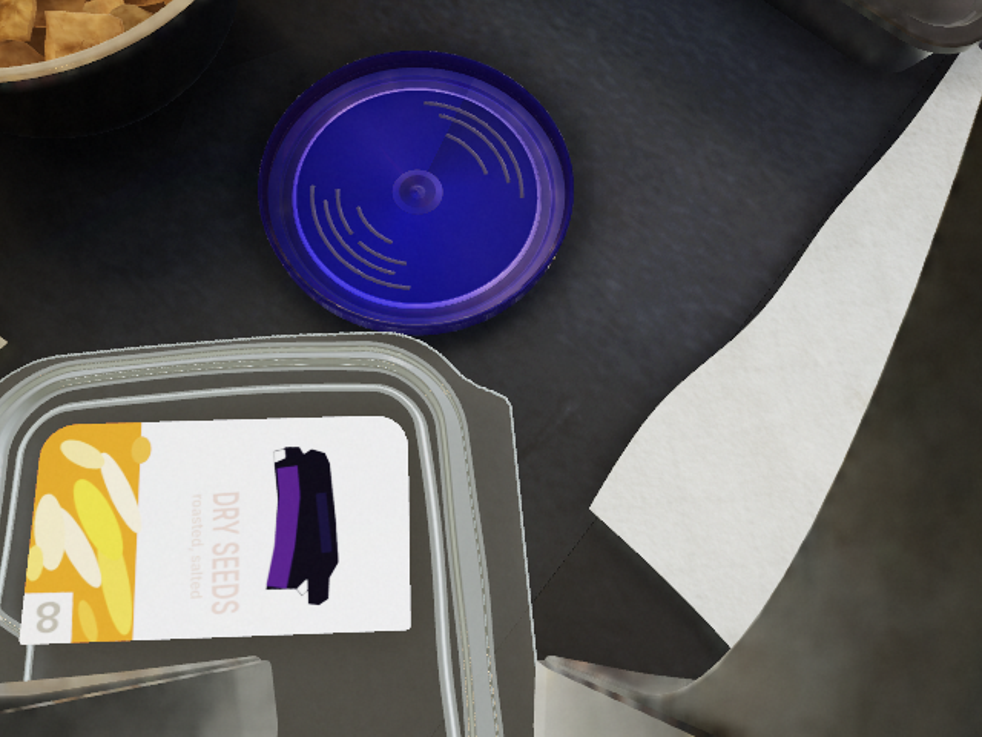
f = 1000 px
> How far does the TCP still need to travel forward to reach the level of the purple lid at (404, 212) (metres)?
0.170 metres
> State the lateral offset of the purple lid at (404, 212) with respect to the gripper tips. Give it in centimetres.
1.1 centimetres left
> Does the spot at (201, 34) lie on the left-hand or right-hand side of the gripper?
left
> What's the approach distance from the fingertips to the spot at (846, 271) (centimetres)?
15.9 centimetres
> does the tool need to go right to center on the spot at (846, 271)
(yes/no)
yes
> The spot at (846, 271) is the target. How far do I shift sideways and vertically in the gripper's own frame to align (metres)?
0.109 metres right, 0.013 metres down
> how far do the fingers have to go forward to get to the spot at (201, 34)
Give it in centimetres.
15.9 centimetres
